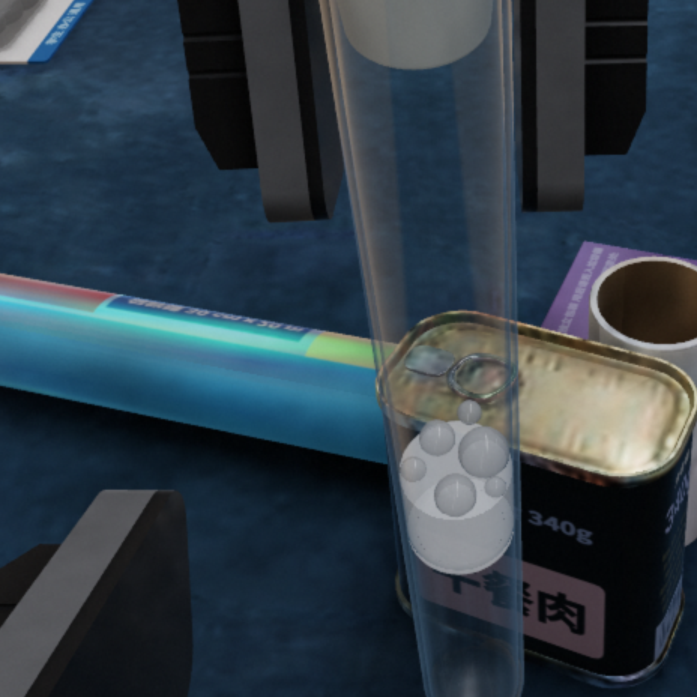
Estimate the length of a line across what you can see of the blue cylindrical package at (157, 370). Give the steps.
Actual size ≈ 4.4 cm
Opposite edges: (149, 415), (171, 303)
Apparent size = √((171 - 149)² + (415 - 303)²) = 114 px
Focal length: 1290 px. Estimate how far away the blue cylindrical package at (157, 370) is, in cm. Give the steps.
Depth = focal length · actual size / apparent size = 1290 · 4.4 / 114 = 49.8 cm
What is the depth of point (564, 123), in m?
0.135
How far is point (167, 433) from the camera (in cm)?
50.6
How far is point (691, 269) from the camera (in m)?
0.431
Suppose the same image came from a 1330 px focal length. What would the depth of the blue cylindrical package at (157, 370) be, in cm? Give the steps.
Depth = focal length · actual size / apparent size = 1330 · 4.4 / 114 = 51.3 cm
